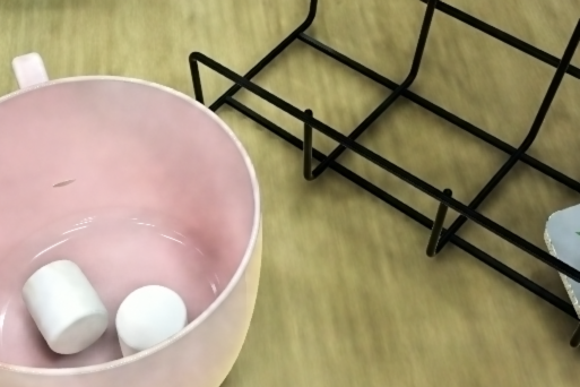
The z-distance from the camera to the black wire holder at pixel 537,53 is 39.3 centimeters.
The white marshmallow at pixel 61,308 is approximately 2.6 centimeters in width.
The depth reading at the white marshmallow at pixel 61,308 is 34.5 centimeters.
